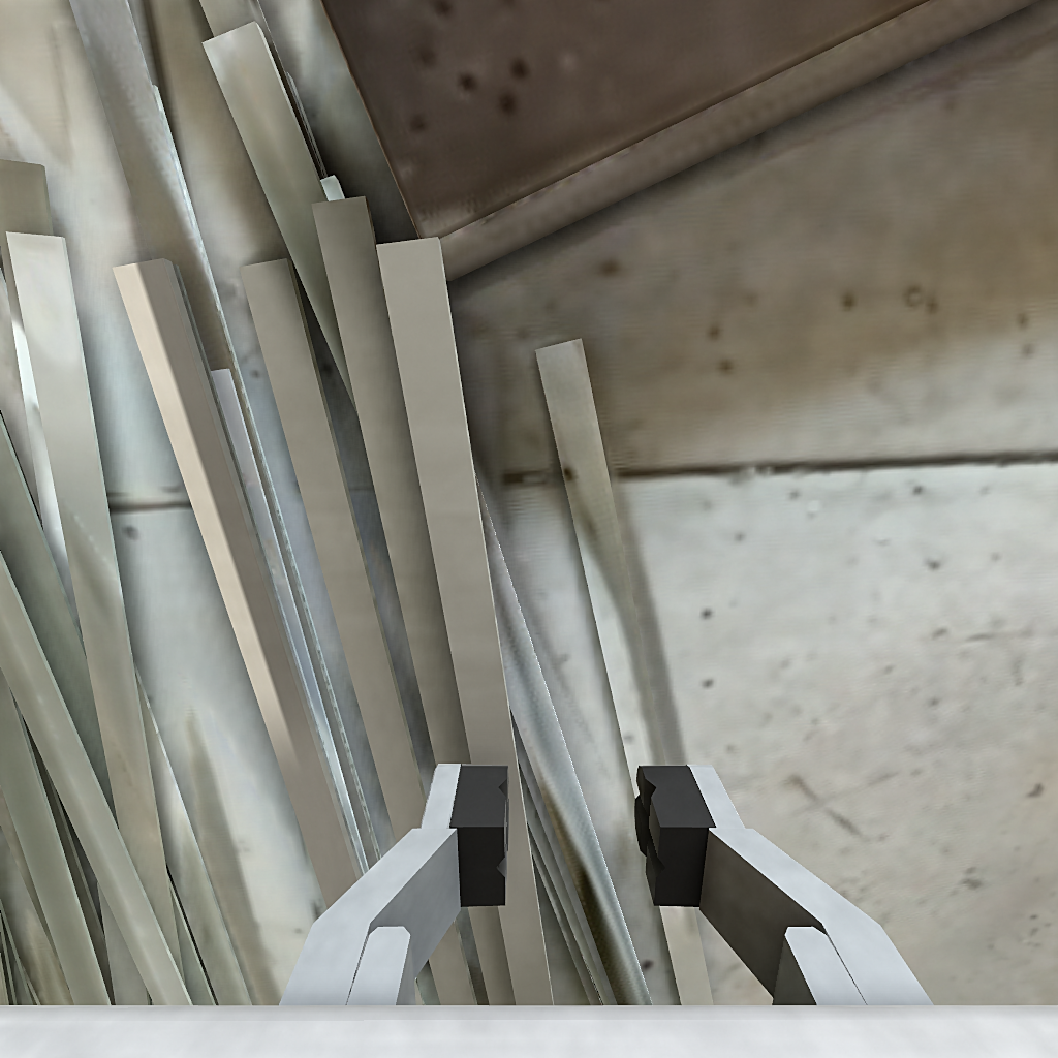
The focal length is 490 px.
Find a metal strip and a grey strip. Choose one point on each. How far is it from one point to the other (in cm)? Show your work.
Metal strip: pixel (286, 723), depth ≈ 13.6 cm
Grey strip: pixel (620, 641), depth ≈ 14.3 cm
Difference in the image plane ≈ 9.7 cm
Depth difference = 14.3 - 13.6 = 0.7 cm
Straight-line distance = √(difference in the image plane² + depth difference²) = √(9.7² + 0.7²) = 9.7 cm
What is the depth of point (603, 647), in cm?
14.3
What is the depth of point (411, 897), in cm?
7.4
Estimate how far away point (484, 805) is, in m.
0.087
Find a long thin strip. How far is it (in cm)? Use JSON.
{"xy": [147, 935], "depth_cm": 15.7}
